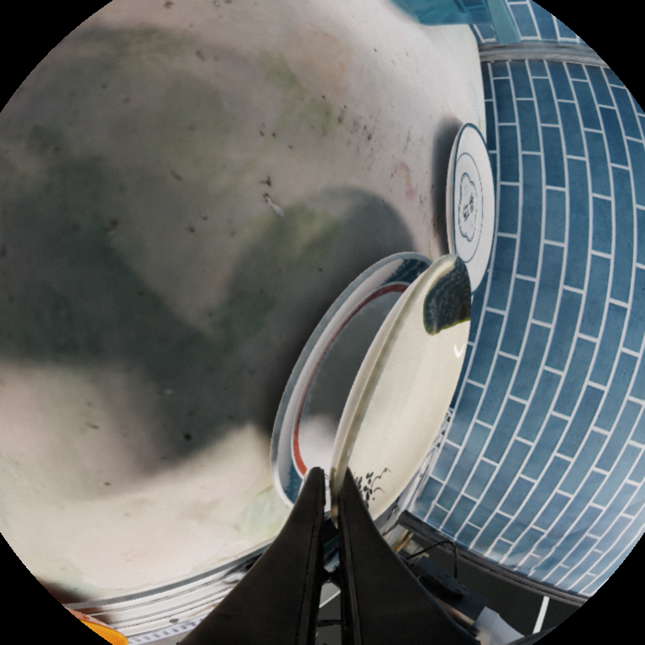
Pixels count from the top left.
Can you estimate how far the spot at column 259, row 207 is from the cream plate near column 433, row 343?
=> 12.8 centimeters
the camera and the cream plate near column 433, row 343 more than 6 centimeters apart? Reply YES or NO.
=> YES
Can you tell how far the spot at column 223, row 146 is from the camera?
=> 7.2 centimeters
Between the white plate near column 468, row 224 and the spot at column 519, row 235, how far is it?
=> 18.0 centimeters
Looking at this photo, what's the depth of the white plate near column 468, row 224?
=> 23.5 centimeters
